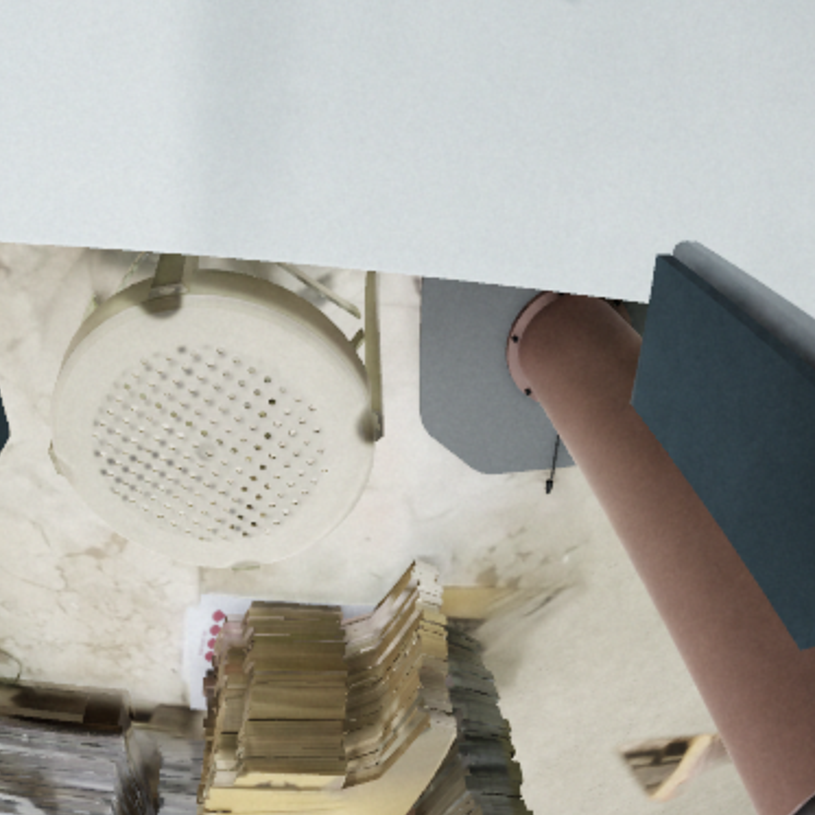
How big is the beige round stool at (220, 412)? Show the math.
Physical size: about 30.5 cm
Opposite edges: (52, 397), (384, 427)
Apparent size = sqrt((384 - 52)^2 + (427 - 397)^2) = 333 px
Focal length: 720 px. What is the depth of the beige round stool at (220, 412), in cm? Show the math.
Depth = focal length * physical size / apparent size = 720 * 30.5 / 333 = 65.9 cm
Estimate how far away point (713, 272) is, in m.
0.07
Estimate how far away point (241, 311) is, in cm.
59.5
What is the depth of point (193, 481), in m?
0.67
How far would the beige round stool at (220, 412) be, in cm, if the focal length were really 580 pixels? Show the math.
Depth = focal length * physical size / apparent size = 580 * 30.5 / 333 = 53.1 cm
